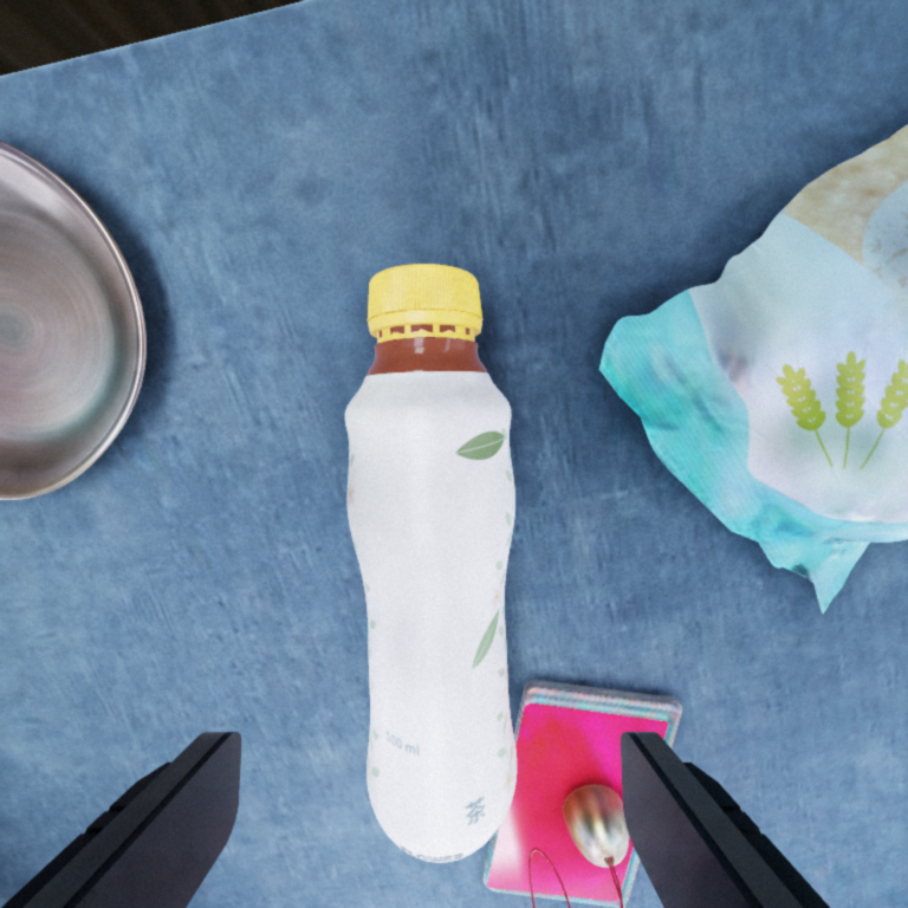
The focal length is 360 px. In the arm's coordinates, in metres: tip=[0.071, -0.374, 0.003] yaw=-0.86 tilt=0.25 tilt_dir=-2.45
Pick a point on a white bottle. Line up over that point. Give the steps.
White bottle: at (440, 735)
Spot straight below the gripper: (438, 661)
Gap right in the image ≈ 0.001 m
Gap up in the image ≈ -0.027 m
Image right, in the arm's axes = (cos(yaw), sin(yaw)) = (cos(-0.86), sin(-0.86)) = (0.652, -0.758)
Image up, in the arm's axes = (-sin(yaw), cos(yaw)) = (0.758, 0.652)
Move = gap right · image right + gap up · image up = 0.001 · (0.652, -0.758) + (-0.027) · (0.758, 0.652) = (-0.020, -0.018) m
Goal = tip + move = (0.071, -0.374) + (-0.020, -0.018) = (0.051, -0.392) m
Length of the move = √((-0.020)² + (-0.018)²) = 0.027 m
Lined up before moving (within 0.02 m)? 0.027 ≥ 0.02, so no
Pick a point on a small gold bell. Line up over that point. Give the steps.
Small gold bell: at (594, 828)
Spot straight below the gripper: (438, 661)
Gap right in the image ≈ 0.072 m
Gap up in the image ≈ -0.114 m
Image right, in the arm's axes = (cos(yaw), sin(yaw)) = (cos(-0.86), sin(-0.86)) = (0.652, -0.758)
Image up, in the arm's axes = (-sin(yaw), cos(yaw)) = (0.758, 0.652)
Move = gap right · image right + gap up · image up = 0.072 · (0.652, -0.758) + (-0.114) · (0.758, 0.652) = (-0.039, -0.129) m
Goal = tip + move = (0.071, -0.374) + (-0.039, -0.129) = (0.032, -0.503) m
Length of the move = √((-0.039)² + (-0.129)²) = 0.135 m
Lined up before moving (within 0.02 m)? 0.135 ≥ 0.02, so no
